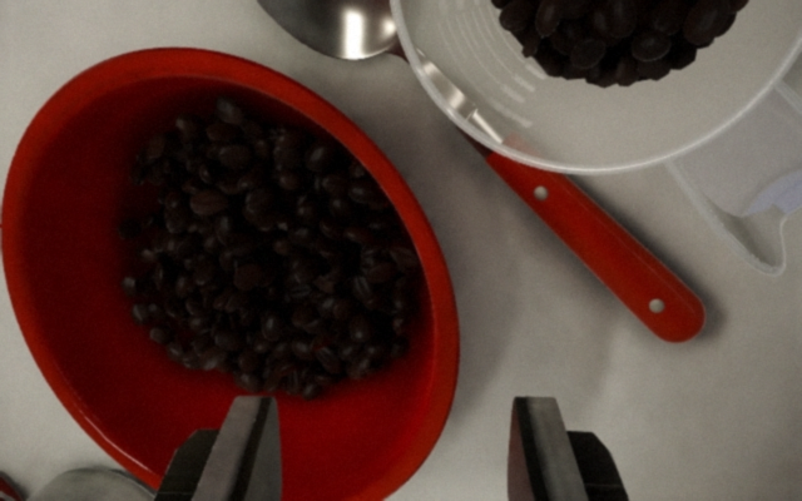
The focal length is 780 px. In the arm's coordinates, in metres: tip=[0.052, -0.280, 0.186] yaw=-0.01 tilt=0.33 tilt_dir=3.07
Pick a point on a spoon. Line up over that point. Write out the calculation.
Spoon: at (533, 184)
Spot straight below the gripper: (536, 204)
Offset right in the image ~ 0.001 m
Offset up in the image ~ 0.011 m
Image right, in the arm's axes = (cos(yaw), sin(yaw)) = (cos(-0.01), sin(-0.01)) = (1.000, -0.010)
Image up, in the arm's axes = (-sin(yaw), cos(yaw)) = (0.010, 1.000)
Move = offset right * image right + offset up * image up = 0.001 * (1.000, -0.010) + 0.011 * (0.010, 1.000) = (0.001, 0.011) m
Goal = tip + move = (0.052, -0.280) + (0.001, 0.011) = (0.053, -0.269) m
Length of the move = sqrt(0.001**2 + 0.011**2) = 0.011 m
Lined up to begin with (within 0.02 m)? 0.011 < 0.02, so yes
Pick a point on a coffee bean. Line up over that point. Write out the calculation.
Coffee bean: at (699, 31)
Spot straight below the gripper: (536, 204)
Offset right in the image ~ 0.042 m
Offset up in the image ~ 0.060 m
Image right, in the arm's axes = (cos(yaw), sin(yaw)) = (cos(-0.01), sin(-0.01)) = (1.000, -0.010)
Image up, in the arm's axes = (-sin(yaw), cos(yaw)) = (0.010, 1.000)
Move = offset right * image right + offset up * image up = 0.042 * (1.000, -0.010) + 0.060 * (0.010, 1.000) = (0.043, 0.060) m
Goal = tip + move = (0.052, -0.280) + (0.043, 0.060) = (0.095, -0.220) m
Length of the move = sqrt(0.043**2 + 0.060**2) = 0.074 m
Lined up to begin with (within 0.02 m)? 0.074 >= 0.02, so no
